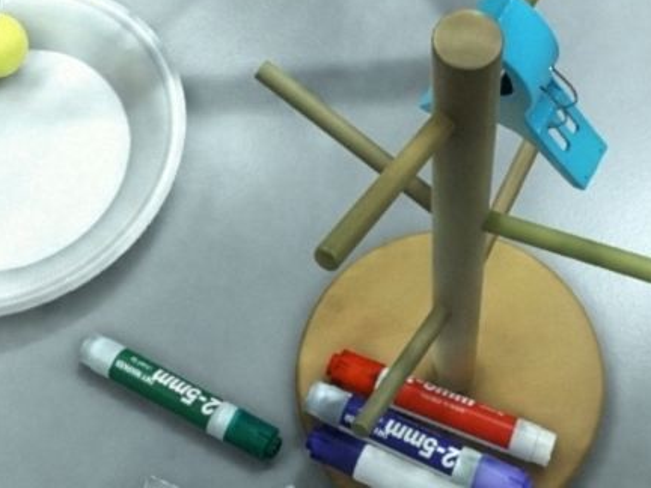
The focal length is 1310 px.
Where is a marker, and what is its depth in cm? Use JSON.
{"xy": [175, 389], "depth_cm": 70.1}
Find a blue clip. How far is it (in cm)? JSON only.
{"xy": [532, 86], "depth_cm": 46.3}
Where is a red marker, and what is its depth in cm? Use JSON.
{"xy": [481, 419], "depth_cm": 67.2}
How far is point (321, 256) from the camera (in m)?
0.393
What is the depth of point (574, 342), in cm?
71.1
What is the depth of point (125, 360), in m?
0.710
